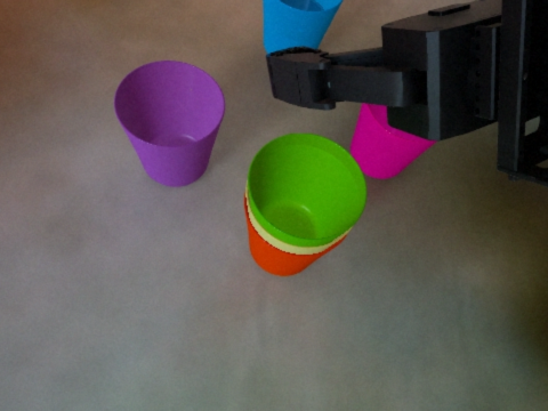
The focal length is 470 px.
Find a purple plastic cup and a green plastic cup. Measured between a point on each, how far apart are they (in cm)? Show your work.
Purple plastic cup: pixel (164, 144), depth ≈ 42.4 cm
Green plastic cup: pixel (300, 170), depth ≈ 35.5 cm
Difference in the image plane ≈ 12.6 cm
Depth difference = 42.4 − 35.5 = 6.9 cm
Total distance = √(difference in the image plane² + depth difference²) = √(12.6² + 6.9²) = 14.4 cm
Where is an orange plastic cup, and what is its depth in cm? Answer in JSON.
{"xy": [273, 259], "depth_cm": 34.2}
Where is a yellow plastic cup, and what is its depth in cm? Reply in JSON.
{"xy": [267, 236], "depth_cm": 30.4}
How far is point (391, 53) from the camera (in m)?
0.242
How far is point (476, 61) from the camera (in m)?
0.218
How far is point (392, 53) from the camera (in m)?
0.241
